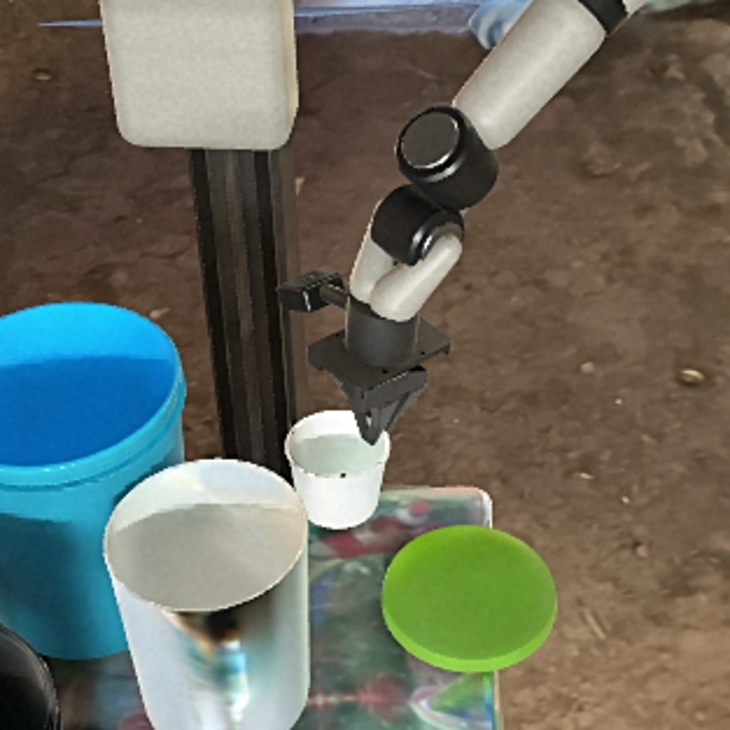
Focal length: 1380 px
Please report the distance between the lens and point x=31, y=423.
approx. 111.0 cm
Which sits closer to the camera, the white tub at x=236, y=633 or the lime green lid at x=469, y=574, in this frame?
the white tub
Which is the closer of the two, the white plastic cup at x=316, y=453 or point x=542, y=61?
point x=542, y=61
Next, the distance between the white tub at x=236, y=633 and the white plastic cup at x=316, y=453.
approx. 30.0 cm
